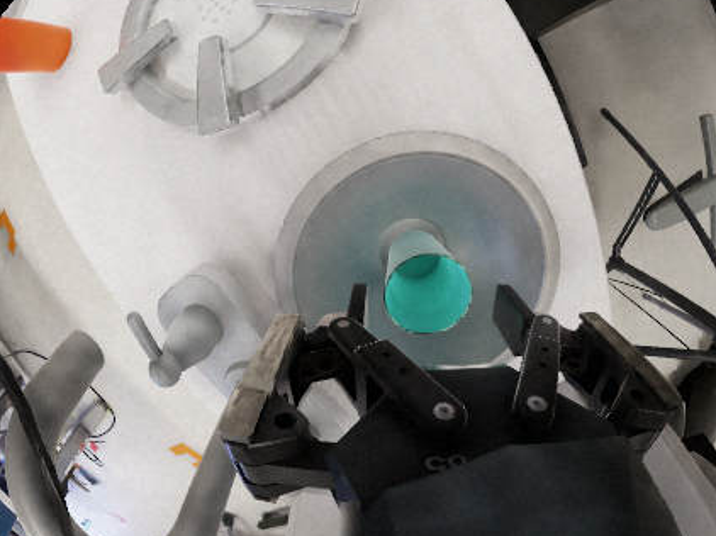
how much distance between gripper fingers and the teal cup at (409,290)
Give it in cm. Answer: 4.9 centimetres
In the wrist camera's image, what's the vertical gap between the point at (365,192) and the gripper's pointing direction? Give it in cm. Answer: 4.8 centimetres up
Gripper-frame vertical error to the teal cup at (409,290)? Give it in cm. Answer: 1.9 centimetres down
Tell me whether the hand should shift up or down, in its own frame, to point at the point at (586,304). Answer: down
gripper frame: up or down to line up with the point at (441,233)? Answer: up
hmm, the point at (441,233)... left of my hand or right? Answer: right
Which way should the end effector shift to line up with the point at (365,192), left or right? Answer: left
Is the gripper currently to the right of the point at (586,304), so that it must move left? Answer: no
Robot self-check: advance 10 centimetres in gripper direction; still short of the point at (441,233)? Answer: no
